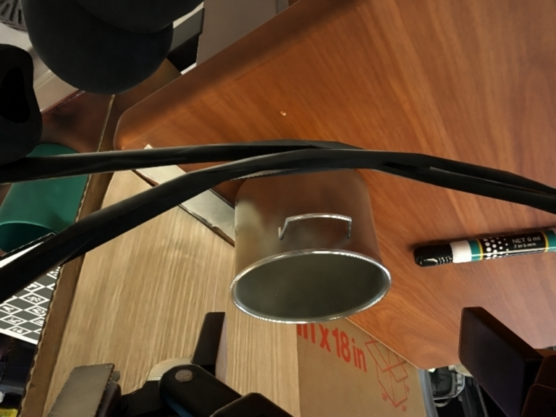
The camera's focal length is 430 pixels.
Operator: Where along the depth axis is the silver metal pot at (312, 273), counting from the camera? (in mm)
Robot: About 309 millimetres
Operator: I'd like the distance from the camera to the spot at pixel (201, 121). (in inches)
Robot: About 9.1 inches
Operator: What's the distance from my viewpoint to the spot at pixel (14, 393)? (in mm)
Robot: About 1471 millimetres
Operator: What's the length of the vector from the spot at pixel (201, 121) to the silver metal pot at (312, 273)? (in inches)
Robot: About 5.5 inches
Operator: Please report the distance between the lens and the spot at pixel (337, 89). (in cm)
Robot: About 21.7 centimetres
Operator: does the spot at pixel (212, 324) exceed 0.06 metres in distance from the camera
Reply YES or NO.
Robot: YES
